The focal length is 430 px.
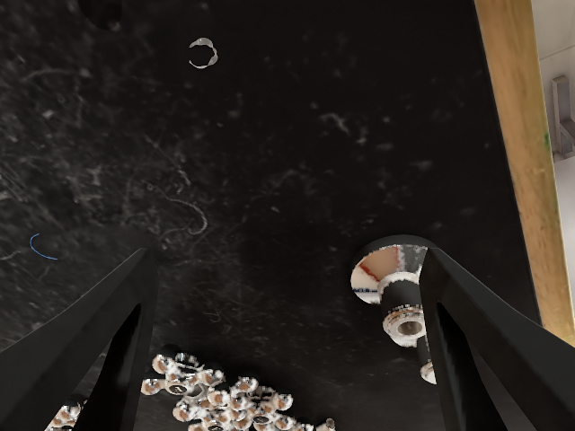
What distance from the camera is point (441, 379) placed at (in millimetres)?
111

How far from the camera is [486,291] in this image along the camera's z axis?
0.315 ft

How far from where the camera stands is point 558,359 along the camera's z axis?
74mm

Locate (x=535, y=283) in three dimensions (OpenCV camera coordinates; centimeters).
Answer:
(15.7, 4.3, 27.5)

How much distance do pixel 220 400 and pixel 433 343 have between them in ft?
0.725

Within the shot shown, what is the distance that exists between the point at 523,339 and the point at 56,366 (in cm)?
8.3

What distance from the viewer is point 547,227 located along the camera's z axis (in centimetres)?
24.4

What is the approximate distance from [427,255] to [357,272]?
13.4 cm

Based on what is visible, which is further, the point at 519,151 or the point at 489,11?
the point at 519,151

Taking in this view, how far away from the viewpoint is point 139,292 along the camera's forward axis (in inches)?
4.37

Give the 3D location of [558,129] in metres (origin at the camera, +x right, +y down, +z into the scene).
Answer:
(0.771, -0.244, 1.233)

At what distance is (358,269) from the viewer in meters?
0.251

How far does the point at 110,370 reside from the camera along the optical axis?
0.352 ft

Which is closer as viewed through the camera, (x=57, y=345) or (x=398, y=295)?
(x=57, y=345)

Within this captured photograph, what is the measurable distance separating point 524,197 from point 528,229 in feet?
0.084

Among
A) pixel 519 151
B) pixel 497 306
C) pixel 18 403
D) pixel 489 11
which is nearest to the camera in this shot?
pixel 18 403

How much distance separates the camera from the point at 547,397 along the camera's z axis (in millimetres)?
68

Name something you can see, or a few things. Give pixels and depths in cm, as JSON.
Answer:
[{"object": "chrome handle", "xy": [258, 407], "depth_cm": 34.0}]
